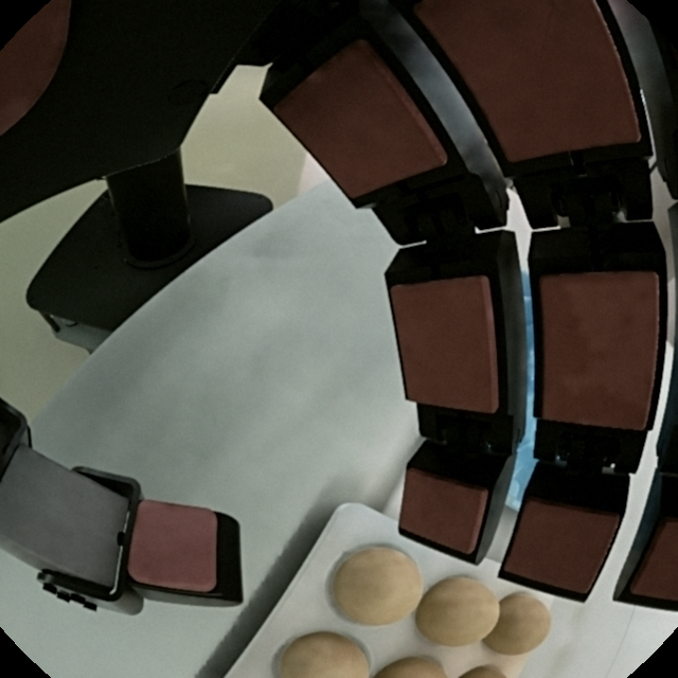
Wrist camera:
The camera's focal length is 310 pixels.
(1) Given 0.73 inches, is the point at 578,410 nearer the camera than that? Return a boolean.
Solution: false
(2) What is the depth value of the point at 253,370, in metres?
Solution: Its depth is about 0.190 metres.
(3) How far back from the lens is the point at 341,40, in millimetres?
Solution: Looks like 32 millimetres.
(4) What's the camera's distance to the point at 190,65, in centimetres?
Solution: The depth is 2.1 centimetres.
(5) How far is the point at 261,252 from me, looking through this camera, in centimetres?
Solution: 24.2 centimetres.
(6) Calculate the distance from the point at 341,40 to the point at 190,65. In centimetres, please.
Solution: Straight line: 2.6 centimetres.
